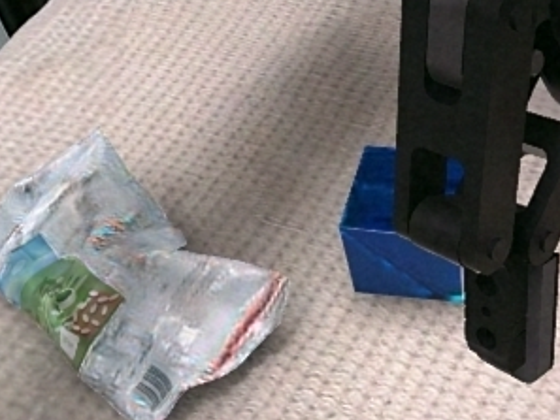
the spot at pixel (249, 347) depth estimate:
48.4 cm
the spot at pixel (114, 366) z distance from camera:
49.3 cm
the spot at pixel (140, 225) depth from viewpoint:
54.8 cm
